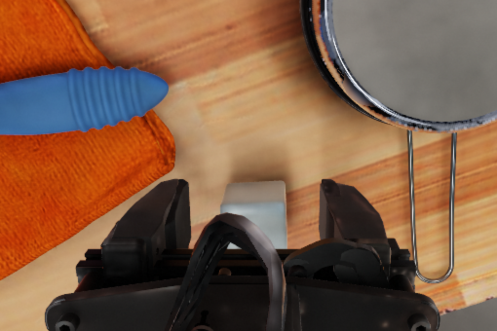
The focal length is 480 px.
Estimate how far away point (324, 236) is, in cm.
17.2
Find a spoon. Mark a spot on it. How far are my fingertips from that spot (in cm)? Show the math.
Where the fingertips would meet: at (255, 206), depth ≈ 18.8 cm
Spoon: at (92, 108), depth ≈ 17.8 cm
Ahead = object depth - fingertip depth = 17.8 - 18.8 = -1.0 cm
Right of the fingertips ≈ -5.9 cm
Down from the fingertips ≈ -3.8 cm
Straight-line distance = √(ahead² + right² + down²) = √((-1.0)² + (-5.9)² + (-3.8)²) = 7.1 cm
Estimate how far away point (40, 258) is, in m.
0.213
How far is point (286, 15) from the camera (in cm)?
18.8
